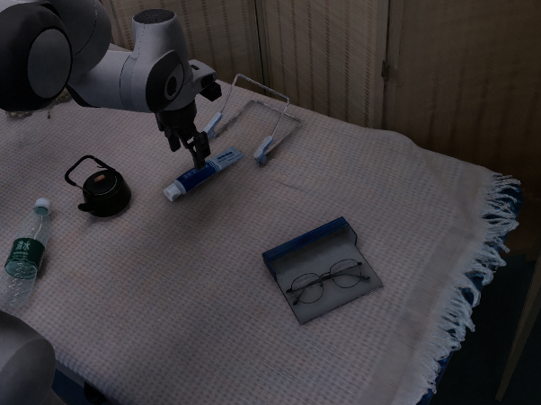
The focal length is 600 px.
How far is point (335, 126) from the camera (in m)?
1.336
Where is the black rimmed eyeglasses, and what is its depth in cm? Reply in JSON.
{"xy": [301, 287], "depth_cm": 102.9}
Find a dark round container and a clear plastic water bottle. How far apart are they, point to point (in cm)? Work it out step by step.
Dark round container: at (110, 198), depth ≈ 119.3 cm
Clear plastic water bottle: at (22, 268), depth ≈ 108.5 cm
Gap in the image plane ≈ 17.9 cm
Depth gap = 119.3 - 108.5 = 10.8 cm
Total distance = √(gap in the image plane² + depth gap²) = √(17.9² + 10.8²) = 20.9 cm
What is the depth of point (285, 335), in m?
0.985
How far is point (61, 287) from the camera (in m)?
1.111
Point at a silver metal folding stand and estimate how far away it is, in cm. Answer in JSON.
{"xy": [210, 134], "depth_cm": 134.5}
